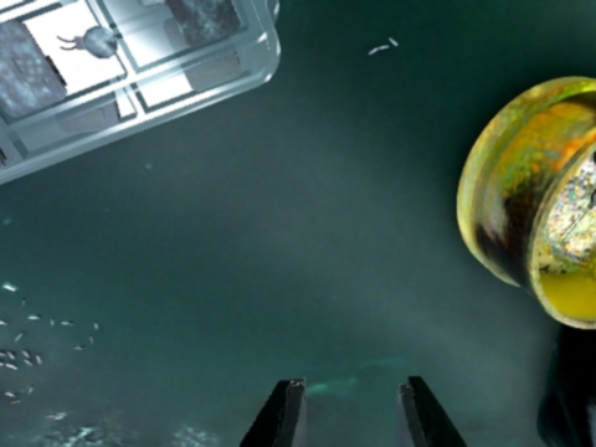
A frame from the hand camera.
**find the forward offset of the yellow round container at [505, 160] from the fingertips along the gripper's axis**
86 mm

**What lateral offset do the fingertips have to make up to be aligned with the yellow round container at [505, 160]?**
right 53 mm

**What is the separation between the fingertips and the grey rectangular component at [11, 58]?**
116 mm

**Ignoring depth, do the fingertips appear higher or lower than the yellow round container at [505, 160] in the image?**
lower

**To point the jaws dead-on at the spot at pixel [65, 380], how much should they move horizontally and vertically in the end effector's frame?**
left 101 mm, down 53 mm

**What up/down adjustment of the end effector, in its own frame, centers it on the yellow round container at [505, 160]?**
up 16 mm

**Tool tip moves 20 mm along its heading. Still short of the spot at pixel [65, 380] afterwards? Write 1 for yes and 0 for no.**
1

